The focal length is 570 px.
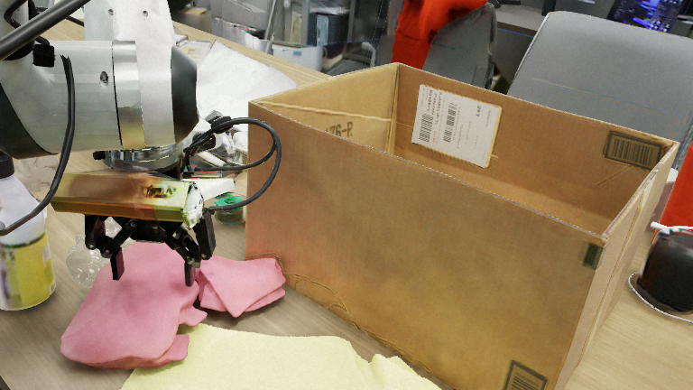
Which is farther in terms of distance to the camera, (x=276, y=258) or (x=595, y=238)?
(x=276, y=258)

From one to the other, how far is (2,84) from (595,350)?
2.436ft

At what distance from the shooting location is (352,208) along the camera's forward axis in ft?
2.283

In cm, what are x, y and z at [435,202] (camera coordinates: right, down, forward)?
(9.6, 0.8, 61.6)

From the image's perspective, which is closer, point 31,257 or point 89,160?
point 31,257

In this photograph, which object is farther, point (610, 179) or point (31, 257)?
point (610, 179)

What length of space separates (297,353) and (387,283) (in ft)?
0.458

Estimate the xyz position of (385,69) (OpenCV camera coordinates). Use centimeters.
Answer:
(6.7, -21.5, 97.9)

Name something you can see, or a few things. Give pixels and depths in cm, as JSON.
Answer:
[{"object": "brown cardboard box", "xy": [487, 288], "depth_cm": 60.8}]

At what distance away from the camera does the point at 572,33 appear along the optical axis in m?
1.433

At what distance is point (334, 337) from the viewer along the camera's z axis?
717mm

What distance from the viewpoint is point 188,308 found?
0.722 metres

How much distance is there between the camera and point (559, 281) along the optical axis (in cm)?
55.3

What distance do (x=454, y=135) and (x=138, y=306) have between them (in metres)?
0.570

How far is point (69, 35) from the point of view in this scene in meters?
1.979

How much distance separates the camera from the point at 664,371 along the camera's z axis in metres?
0.744

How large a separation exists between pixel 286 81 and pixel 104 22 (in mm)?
800

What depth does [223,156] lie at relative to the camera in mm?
1172
